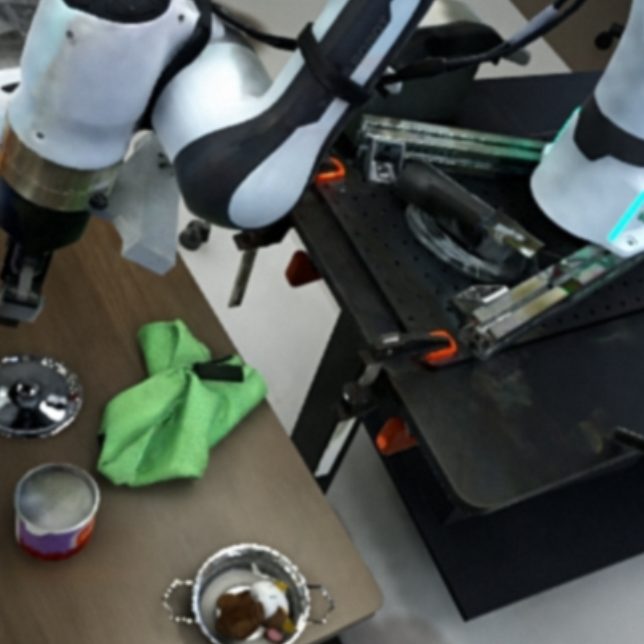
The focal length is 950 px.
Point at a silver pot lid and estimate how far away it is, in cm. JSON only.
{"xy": [2, 399], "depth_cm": 88.3}
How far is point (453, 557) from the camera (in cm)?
157.7
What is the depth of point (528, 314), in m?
1.003
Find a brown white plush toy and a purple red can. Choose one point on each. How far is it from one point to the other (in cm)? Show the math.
Brown white plush toy: at (263, 600), depth ~ 80.0 cm
Purple red can: at (50, 547), depth ~ 78.6 cm
Difference in the image plane ~ 18.1 cm
Depth difference = 80.0 - 78.6 = 1.4 cm
Distance = sqrt(difference in the image plane**2 + depth difference**2) = sqrt(18.1**2 + 1.4**2) = 18.2 cm
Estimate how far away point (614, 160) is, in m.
1.041
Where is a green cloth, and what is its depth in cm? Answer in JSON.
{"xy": [176, 445], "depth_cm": 86.5}
